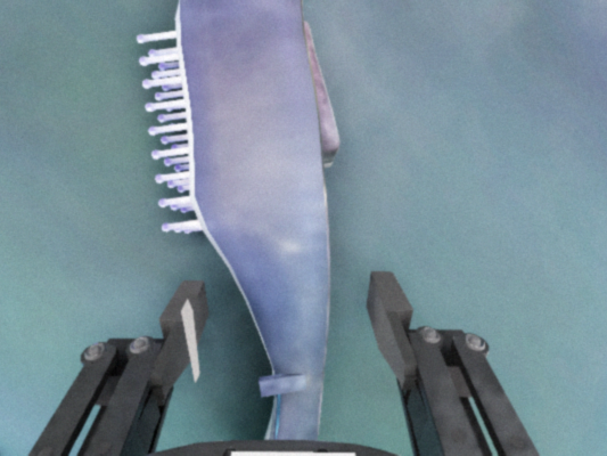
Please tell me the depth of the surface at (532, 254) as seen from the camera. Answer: 15.3 centimetres.
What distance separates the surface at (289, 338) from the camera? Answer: 8.8 centimetres.
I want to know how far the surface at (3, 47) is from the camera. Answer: 11.3 centimetres.
